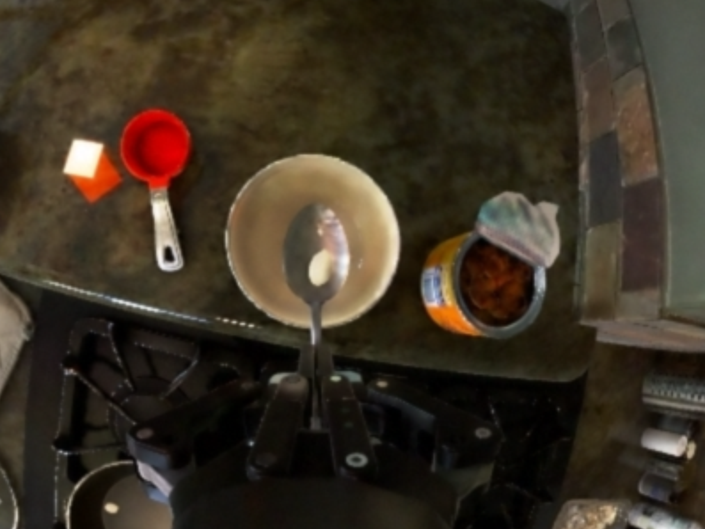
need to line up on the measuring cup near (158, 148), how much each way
130 mm left; 120 mm up
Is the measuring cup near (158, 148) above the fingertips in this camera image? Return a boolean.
true
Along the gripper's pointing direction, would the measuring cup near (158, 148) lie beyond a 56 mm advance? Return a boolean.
true
